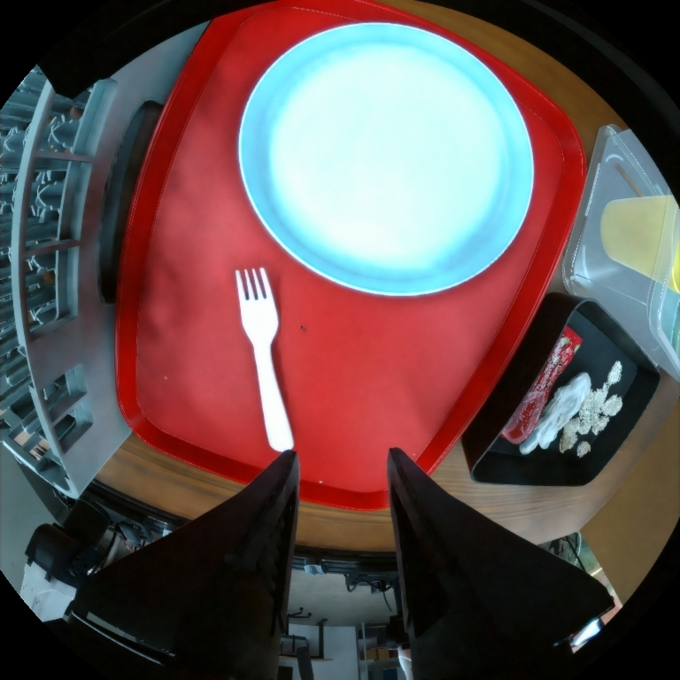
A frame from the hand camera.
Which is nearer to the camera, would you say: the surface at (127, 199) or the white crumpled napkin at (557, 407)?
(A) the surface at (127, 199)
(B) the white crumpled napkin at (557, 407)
(A)
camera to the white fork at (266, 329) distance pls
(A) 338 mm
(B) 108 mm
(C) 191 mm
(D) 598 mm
(C)
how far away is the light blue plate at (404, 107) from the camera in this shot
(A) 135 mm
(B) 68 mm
(A)
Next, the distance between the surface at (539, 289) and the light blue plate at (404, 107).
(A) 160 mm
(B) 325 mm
(A)
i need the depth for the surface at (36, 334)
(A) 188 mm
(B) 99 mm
(B)
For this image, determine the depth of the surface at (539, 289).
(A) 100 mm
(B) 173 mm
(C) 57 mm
(B)
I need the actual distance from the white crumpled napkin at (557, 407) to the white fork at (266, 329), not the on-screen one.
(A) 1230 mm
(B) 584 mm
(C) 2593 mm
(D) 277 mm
(D)
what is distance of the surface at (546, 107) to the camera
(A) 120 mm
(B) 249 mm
(A)
